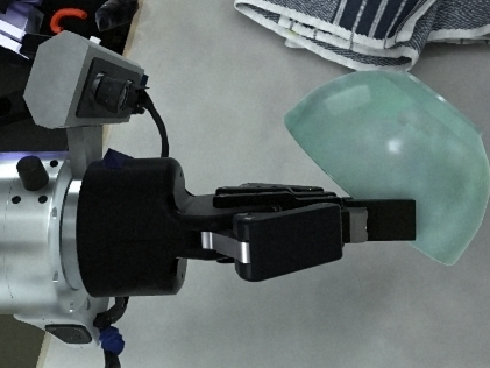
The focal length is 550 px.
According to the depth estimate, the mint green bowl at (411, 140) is 30.5 cm from the camera.
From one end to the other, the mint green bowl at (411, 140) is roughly 12.4 cm.
